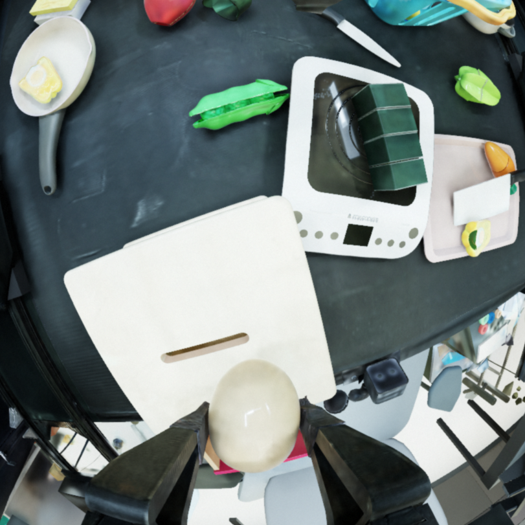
What distance lies between the green vegetable near (264, 106) and the tips of the gripper?
Options: 9 inches | 5 inches
9 inches
What distance lies between the knife near (369, 43) and the tips of the gripper?
Options: 14 inches | 24 inches
14 inches
